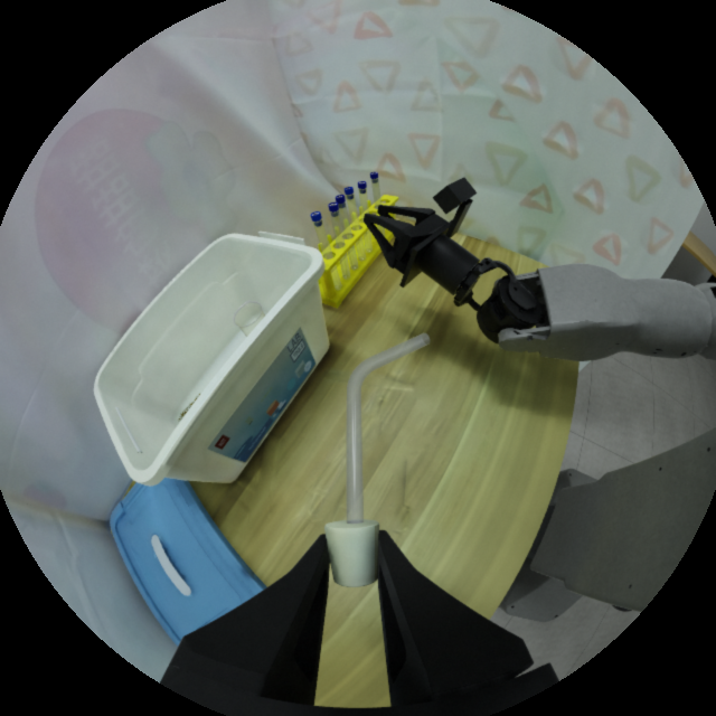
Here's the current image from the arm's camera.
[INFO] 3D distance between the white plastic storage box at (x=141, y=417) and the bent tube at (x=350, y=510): 14.9 inches
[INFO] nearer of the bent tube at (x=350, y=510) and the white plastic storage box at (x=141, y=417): The bent tube
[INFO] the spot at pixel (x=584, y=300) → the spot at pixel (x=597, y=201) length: 14.6 inches
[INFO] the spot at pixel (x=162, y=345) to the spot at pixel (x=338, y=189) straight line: 23.4 inches
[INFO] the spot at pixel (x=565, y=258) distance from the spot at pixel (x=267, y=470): 29.3 inches
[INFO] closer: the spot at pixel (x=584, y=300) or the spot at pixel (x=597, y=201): The spot at pixel (x=584, y=300)
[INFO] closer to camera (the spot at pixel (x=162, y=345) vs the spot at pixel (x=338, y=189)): The spot at pixel (x=162, y=345)
